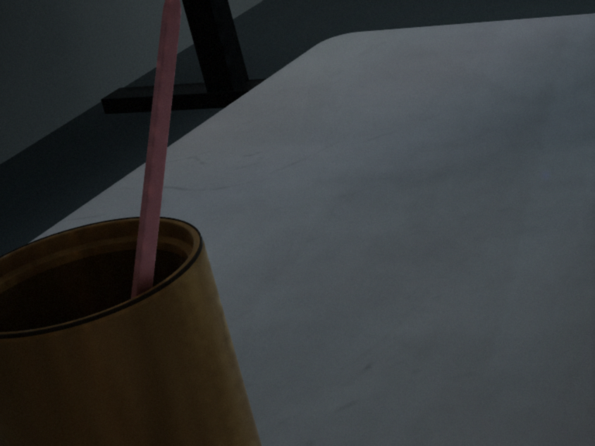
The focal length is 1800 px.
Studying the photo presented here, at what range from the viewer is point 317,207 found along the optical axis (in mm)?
938

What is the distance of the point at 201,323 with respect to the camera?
1.769 feet

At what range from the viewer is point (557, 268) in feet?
2.594

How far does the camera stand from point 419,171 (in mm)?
950

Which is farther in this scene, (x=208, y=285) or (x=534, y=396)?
(x=534, y=396)

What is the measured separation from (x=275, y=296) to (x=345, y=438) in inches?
6.28

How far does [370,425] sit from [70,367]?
204 mm

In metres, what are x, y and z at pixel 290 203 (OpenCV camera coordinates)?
(-0.004, -0.010, 0.954)

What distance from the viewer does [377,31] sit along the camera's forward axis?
1233 mm

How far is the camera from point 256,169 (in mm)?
1019

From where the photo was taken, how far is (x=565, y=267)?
0.789 meters

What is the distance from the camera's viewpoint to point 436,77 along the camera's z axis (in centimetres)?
109.9

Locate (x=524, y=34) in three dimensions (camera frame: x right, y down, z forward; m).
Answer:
(0.144, -0.119, 1.139)

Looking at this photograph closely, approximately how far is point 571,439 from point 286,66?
596mm

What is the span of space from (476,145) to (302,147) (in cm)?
11.6

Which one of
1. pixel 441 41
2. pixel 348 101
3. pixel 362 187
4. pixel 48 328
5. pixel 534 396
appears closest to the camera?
pixel 48 328

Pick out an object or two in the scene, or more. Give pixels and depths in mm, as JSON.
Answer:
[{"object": "pink stick", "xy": [154, 205], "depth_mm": 507}]

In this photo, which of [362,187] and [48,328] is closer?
[48,328]
